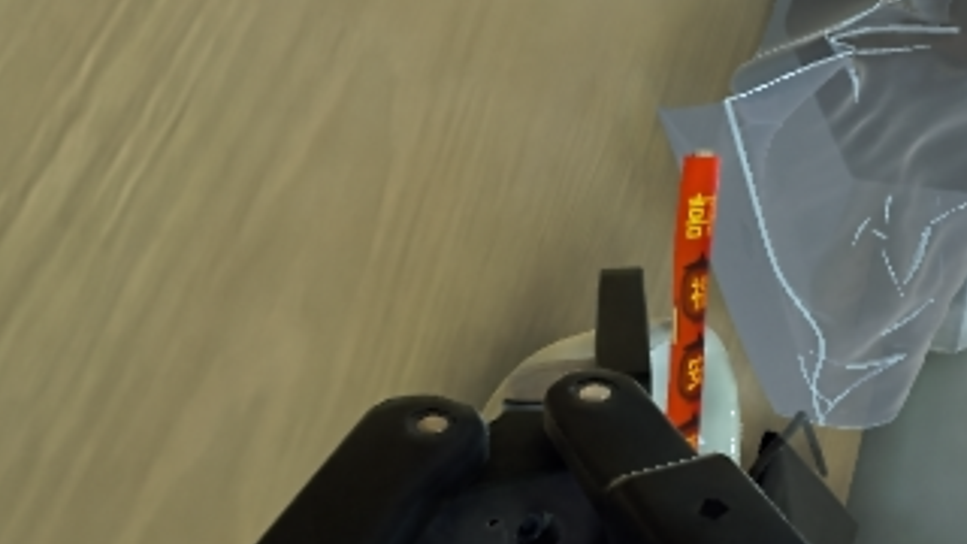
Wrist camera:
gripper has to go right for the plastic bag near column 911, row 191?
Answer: Yes.
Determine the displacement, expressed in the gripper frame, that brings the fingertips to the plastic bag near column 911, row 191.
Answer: Right by 11.6 cm, down by 9.0 cm, forward by 32.8 cm.
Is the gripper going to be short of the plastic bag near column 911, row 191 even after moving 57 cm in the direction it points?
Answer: No.
